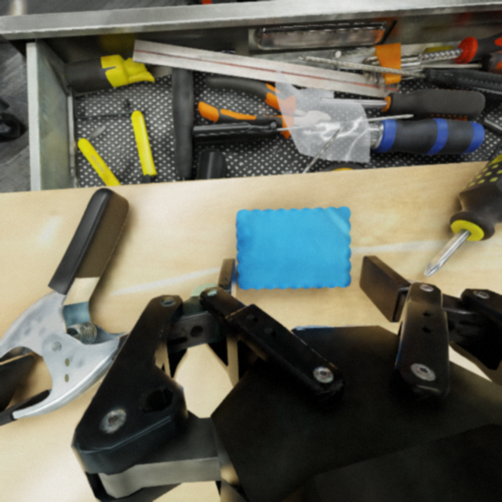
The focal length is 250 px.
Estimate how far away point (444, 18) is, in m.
0.273
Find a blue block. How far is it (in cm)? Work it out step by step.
Location: (321, 246)
Opposite edges: (236, 250), (348, 246)
Size in the image = sqrt((348 - 236)^2 + (250 - 246)^2) = 112 px
Physical size ≈ 6.2 cm
Depth = focal length * physical size / size in the image = 250 * 6.2 / 112 = 13.8 cm
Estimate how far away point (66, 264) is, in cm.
13.7
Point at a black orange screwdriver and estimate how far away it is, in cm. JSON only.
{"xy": [434, 101], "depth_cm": 26.8}
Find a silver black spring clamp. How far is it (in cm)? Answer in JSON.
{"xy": [80, 347], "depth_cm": 13.6}
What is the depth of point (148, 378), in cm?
6.7
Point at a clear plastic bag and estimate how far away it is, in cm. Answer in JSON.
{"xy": [308, 110], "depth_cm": 27.4}
